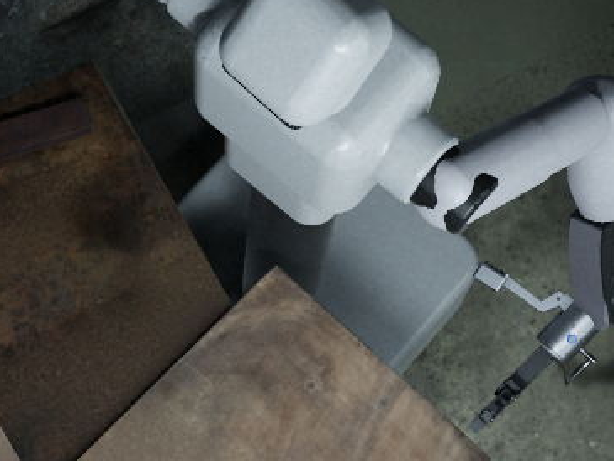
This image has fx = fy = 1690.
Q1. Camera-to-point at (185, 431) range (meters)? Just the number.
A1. 2.37

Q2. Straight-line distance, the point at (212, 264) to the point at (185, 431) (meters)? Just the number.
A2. 0.59

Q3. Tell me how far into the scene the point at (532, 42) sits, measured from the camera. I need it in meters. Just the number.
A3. 3.40

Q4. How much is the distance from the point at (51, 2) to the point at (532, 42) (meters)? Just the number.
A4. 0.97

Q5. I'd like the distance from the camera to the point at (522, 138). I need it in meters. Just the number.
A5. 2.01

